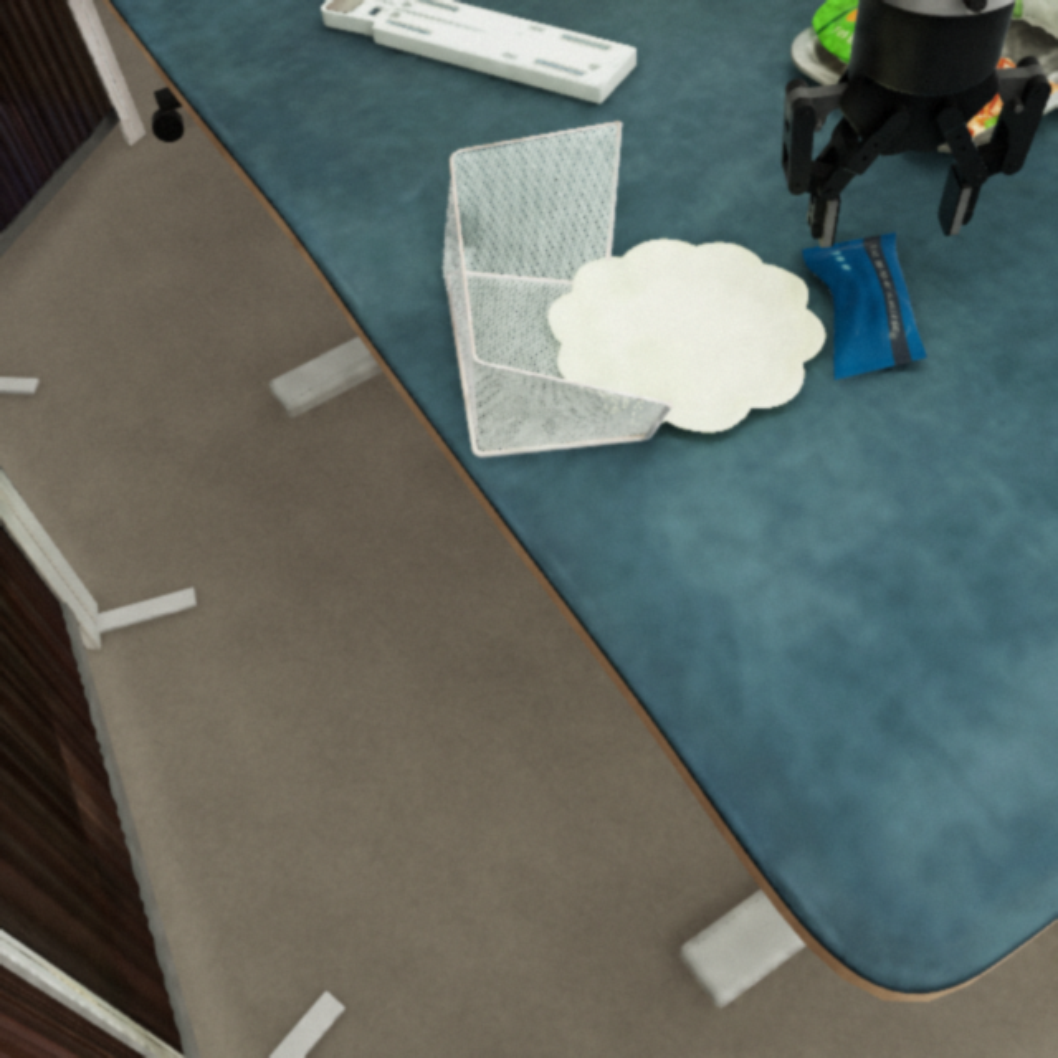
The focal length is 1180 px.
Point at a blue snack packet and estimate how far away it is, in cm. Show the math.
Pixel: (873, 303)
Endpoints: (833, 311), (907, 292)
Size in pixels = sqrt((907 - 833)^2 + (311 - 292)^2) = 76 px
True size ≈ 4.8 cm
Depth = focal length * true size / size in pixels = 1180 * 4.8 / 76 = 74.5 cm
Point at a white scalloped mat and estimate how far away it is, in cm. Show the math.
Pixel: (667, 344)
Endpoints: (575, 277), (803, 381)
Size in pixels = sqrt((803 - 575)^2 + (381 - 277)^2) = 251 px
True size ≈ 16.9 cm
Depth = focal length * true size / size in pixels = 1180 * 16.9 / 251 = 79.5 cm
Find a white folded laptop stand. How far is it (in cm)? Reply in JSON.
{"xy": [579, 76], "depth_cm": 91.1}
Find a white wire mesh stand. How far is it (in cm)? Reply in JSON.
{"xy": [467, 381], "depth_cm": 75.1}
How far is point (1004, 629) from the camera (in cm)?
62.1
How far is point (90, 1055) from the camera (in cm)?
41.8
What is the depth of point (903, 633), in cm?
62.5
